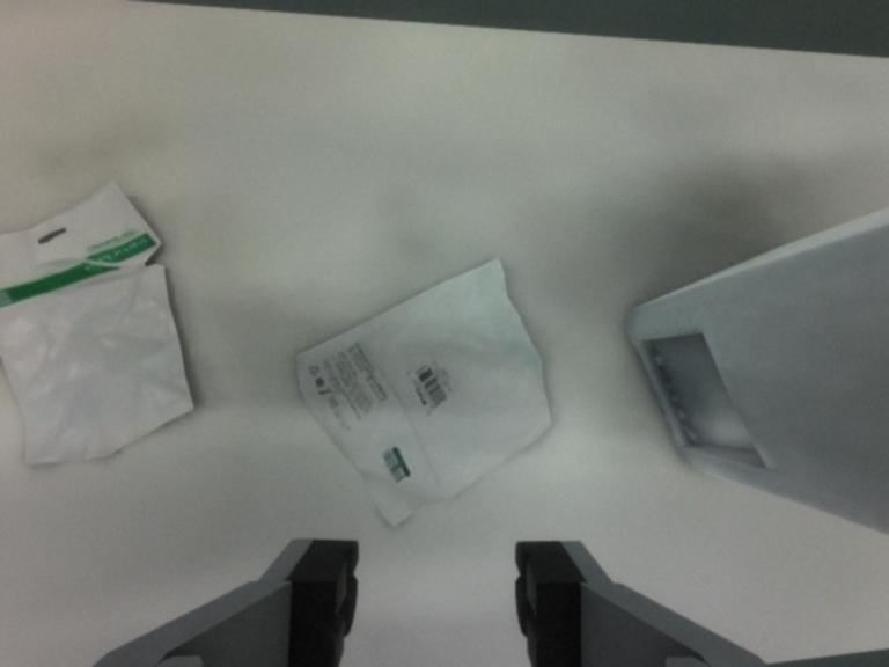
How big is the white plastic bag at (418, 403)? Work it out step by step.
True size: about 18.4 cm
Endpoints: (335, 445), (534, 346)
Size in pixels = sqrt((534 - 335)^2 + (445 - 346)^2) = 222 px
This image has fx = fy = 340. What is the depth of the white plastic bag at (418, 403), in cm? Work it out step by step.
Distance = focal length * true size / size in pixels = 340 * 18.4 / 222 = 28.2 cm
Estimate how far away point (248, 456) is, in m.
0.27
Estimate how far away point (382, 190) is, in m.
0.31
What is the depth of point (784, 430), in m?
0.20
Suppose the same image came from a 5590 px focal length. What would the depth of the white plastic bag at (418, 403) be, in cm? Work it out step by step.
Distance = focal length * true size / size in pixels = 5590 * 18.4 / 222 = 463.3 cm
